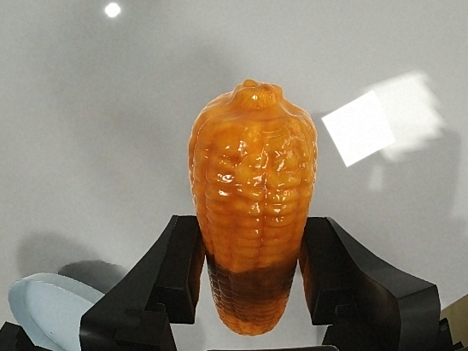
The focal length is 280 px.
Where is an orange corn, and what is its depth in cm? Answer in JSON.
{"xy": [247, 257], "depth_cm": 9.1}
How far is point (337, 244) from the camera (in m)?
0.10
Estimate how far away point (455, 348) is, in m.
0.31
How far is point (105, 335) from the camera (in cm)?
6.2
